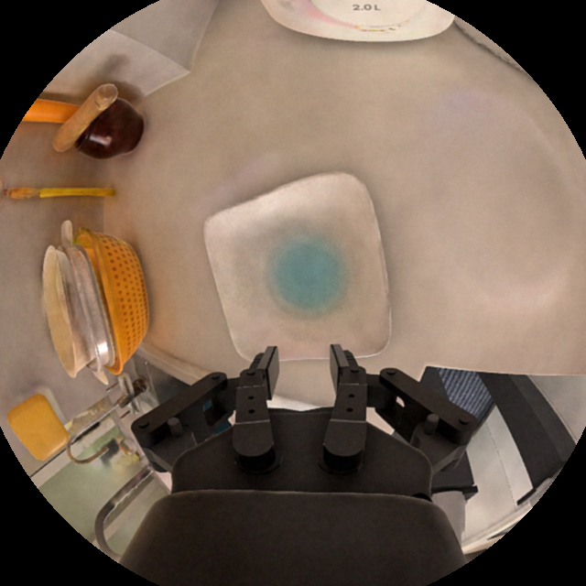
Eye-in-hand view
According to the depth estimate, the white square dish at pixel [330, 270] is 207 millimeters from the camera.
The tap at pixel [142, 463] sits 349 millimeters from the camera.
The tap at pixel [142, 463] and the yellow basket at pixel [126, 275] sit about 492 millimeters from each other.
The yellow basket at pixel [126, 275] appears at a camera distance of 248 millimeters.
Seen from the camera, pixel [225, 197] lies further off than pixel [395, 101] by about 82 millimeters.
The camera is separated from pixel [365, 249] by 178 millimeters.
